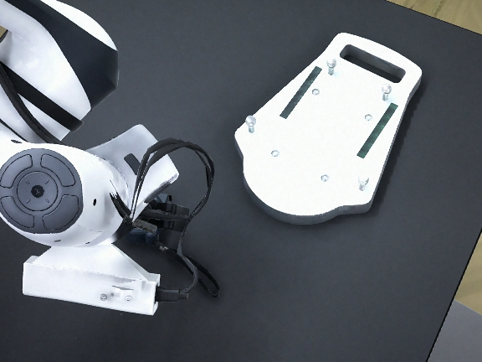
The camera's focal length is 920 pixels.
Q: Tell me if the thick white plate at (291,139) is wider than 8 centimetres.
A: yes
Q: From where this photo was taken, how far away is the thick white plate at (291,139)? Round it.
A: 113 centimetres
